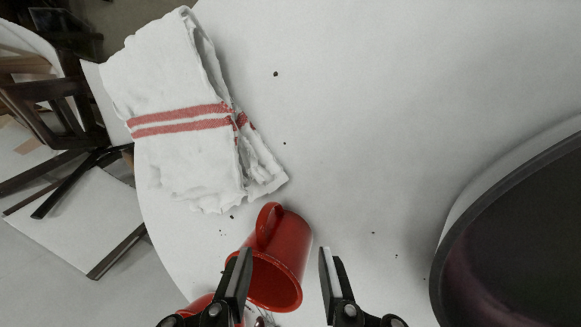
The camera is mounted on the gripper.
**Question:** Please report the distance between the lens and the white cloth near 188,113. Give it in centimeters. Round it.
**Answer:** 19 cm

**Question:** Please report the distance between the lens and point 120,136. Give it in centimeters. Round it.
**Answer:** 84 cm

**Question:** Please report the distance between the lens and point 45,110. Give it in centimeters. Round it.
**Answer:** 121 cm

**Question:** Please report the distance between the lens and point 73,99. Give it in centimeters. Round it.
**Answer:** 82 cm

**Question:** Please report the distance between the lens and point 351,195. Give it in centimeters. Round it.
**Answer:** 21 cm

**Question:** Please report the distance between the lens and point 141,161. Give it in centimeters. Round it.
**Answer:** 31 cm

